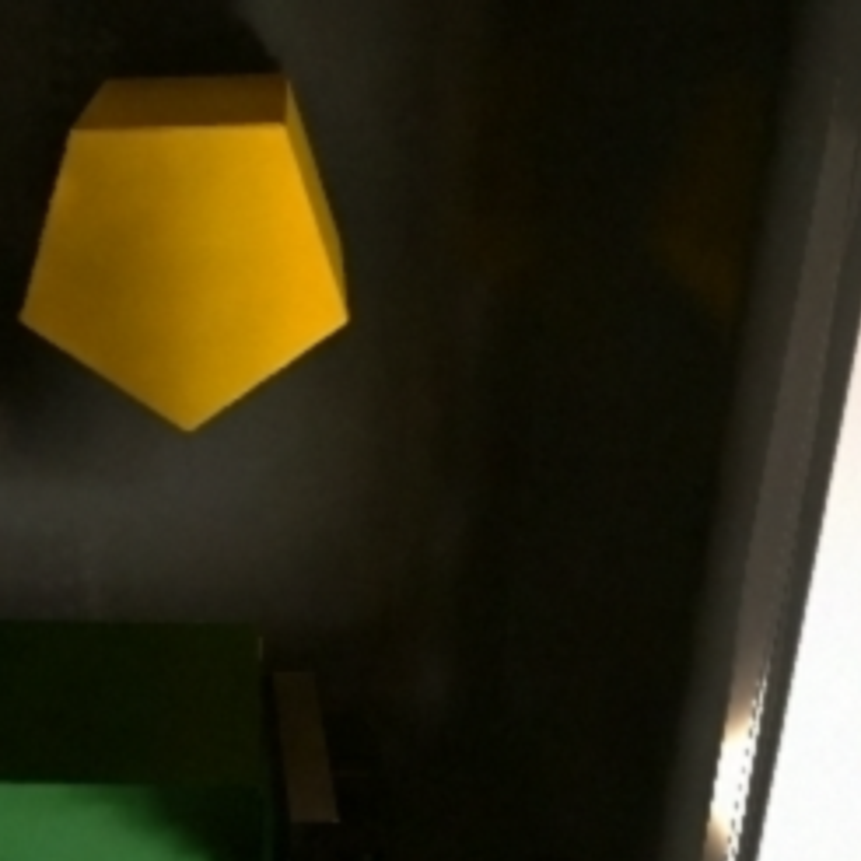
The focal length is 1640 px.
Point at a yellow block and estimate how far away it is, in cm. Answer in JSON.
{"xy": [187, 218], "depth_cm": 19.4}
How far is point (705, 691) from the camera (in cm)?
18.7
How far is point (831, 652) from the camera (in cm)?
18.9
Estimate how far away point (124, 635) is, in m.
0.21
